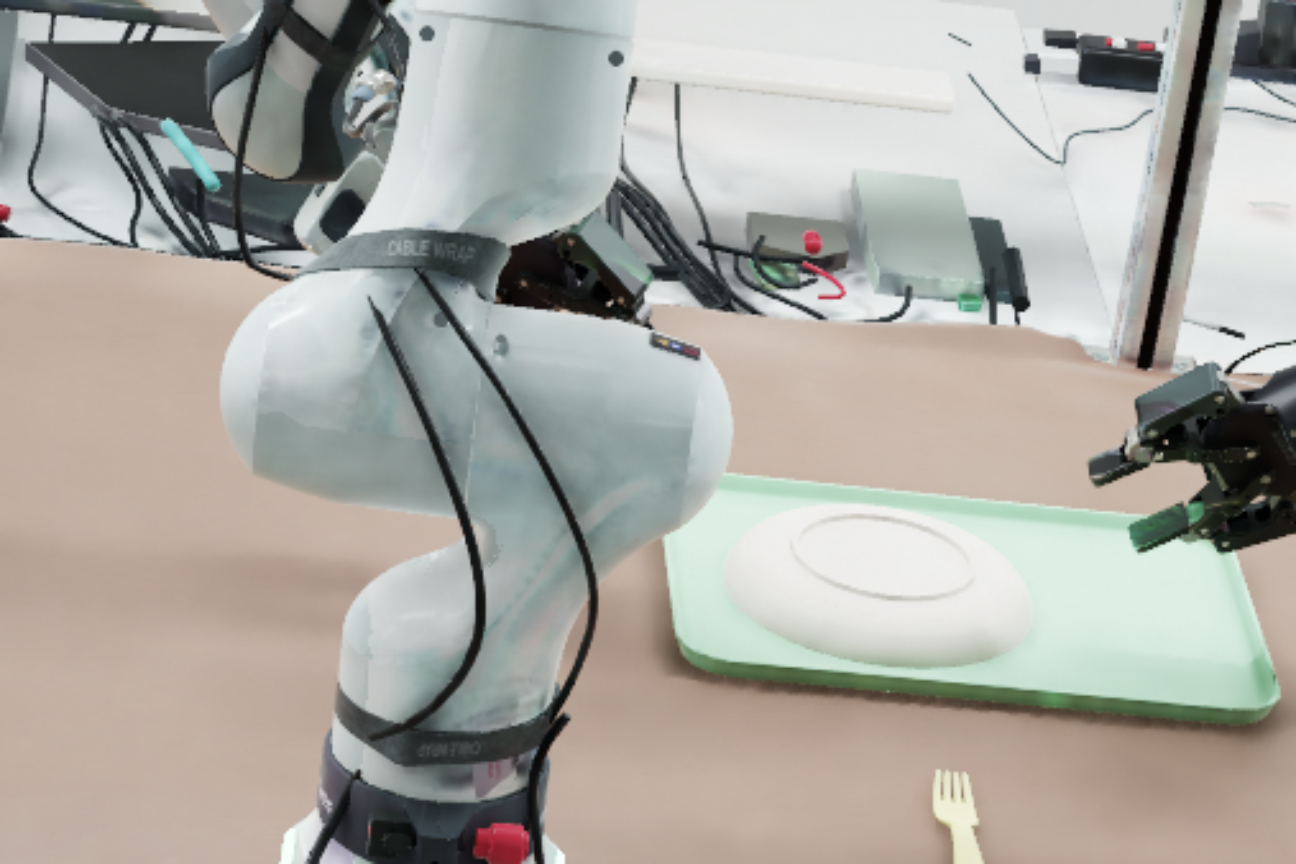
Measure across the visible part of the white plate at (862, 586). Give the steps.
Real size ≈ 19.5 cm
Edge pixels: (726, 560), (1032, 611)
Size in the image = √((1032 − 726)² + (611 − 560)²) = 310 px
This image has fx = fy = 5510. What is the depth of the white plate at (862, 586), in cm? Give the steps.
Depth = focal length × real size ÷ size in the image = 5510 × 19.5 ÷ 310 = 346.6 cm
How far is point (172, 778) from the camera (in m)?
3.143
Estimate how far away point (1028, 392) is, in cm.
379.4
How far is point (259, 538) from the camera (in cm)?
343.0
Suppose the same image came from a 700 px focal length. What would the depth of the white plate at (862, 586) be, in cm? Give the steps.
Depth = focal length × real size ÷ size in the image = 700 × 19.5 ÷ 310 = 44.0 cm
